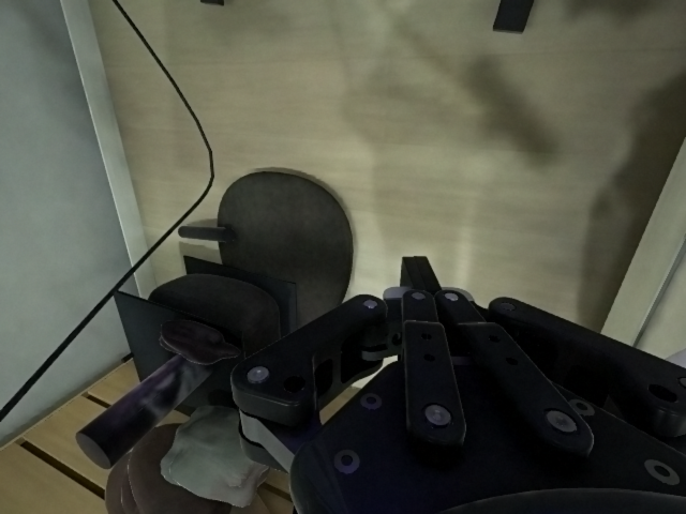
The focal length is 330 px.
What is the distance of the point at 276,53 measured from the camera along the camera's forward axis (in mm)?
1060

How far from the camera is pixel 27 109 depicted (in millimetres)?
1165

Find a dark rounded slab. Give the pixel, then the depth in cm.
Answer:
(306, 236), 116.7 cm

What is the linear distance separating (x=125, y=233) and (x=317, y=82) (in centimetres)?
117.8

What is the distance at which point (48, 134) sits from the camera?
123.5 cm

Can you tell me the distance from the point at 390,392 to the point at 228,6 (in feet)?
4.403

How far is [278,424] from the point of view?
82 millimetres

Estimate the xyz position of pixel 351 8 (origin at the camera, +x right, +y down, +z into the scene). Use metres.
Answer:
(0.023, -0.701, 0.929)

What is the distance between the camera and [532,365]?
8.4cm

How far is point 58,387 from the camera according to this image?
1.440 metres

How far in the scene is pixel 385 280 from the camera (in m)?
1.226

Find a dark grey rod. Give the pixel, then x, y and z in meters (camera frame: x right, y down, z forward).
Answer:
[209,232], at (-0.522, -0.094, 1.293)

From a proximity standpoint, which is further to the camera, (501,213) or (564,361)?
(501,213)

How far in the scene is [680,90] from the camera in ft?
2.431

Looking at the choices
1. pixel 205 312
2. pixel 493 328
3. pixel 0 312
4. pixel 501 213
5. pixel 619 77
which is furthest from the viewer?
pixel 0 312

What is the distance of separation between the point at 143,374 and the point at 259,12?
54.15 inches

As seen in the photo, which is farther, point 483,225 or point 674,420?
point 483,225

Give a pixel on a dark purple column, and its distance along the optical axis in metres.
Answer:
(108, 449), 0.805 metres

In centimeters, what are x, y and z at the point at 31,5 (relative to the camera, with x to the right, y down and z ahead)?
(-105.8, -85.4, 112.3)

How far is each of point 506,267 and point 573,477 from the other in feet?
3.544
